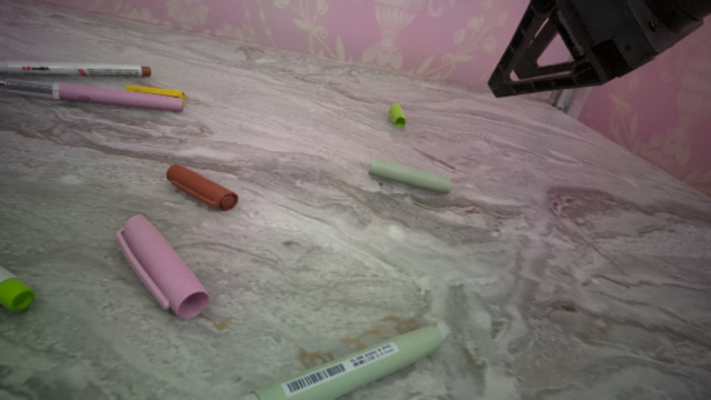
how far away is the white pen at 143,71 from the camera in this shot
Measure in mm. Format: JSON -> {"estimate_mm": 380}
Estimate how far from the lens the pale green pen cap at 414,173 is. Measure in mm. Format: JSON -> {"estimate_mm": 309}
Can you tell me which is farther away, the yellow pen cap at 128,88 or the pink pen cap at 166,269? Format: JSON -> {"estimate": "yellow pen cap"}
